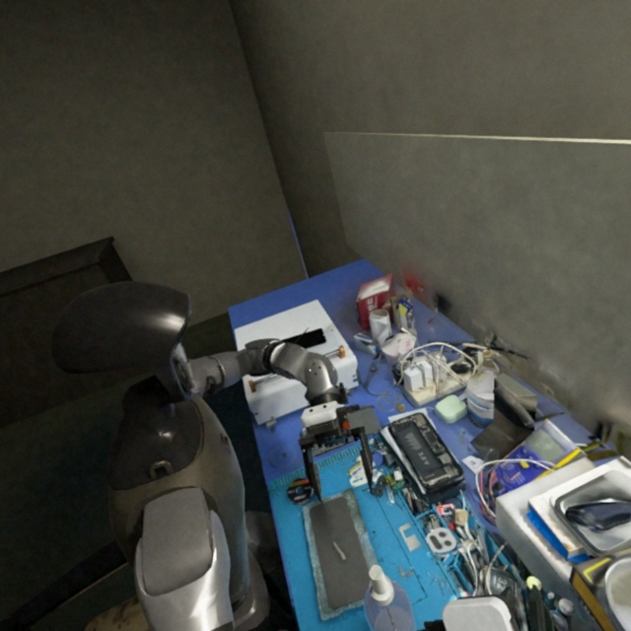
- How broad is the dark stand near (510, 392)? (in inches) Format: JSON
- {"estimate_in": 2.9}
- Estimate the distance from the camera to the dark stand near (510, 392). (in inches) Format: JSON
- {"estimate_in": 23.4}
